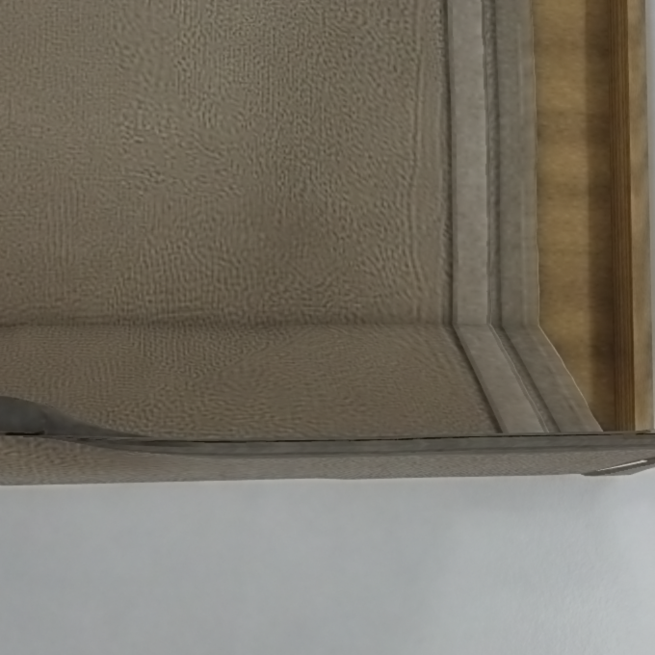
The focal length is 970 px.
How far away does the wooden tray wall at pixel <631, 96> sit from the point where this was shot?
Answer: 392 millimetres.
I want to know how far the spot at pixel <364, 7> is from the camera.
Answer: 385 millimetres.
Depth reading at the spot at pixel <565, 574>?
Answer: 399 millimetres.
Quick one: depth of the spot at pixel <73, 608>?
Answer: 361 millimetres.
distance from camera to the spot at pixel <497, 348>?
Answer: 372 millimetres.
